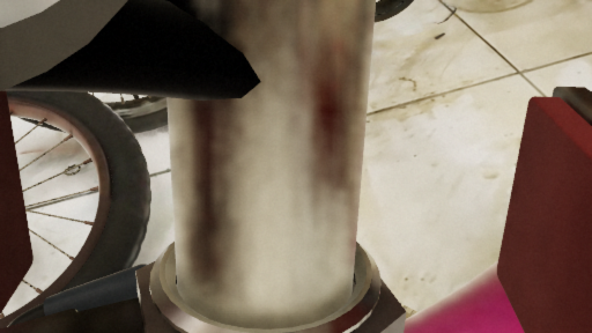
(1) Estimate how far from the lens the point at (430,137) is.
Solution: 80.9 cm
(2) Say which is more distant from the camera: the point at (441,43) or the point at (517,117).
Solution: the point at (441,43)
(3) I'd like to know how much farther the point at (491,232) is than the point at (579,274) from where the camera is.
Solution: 59.9 cm
